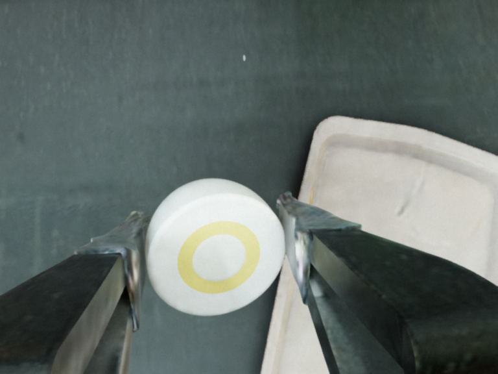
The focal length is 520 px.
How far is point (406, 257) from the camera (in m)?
0.101
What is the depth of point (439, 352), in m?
0.075
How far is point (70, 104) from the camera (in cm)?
36.0
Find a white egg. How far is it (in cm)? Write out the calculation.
Location: (225, 225)
Endpoints: (145, 247), (285, 247)
Size in pixels = 285 - 145 = 140 px
Actual size ≈ 3.9 cm
Depth = focal length × actual size / size in pixels = 520 × 3.9 / 140 = 14.5 cm
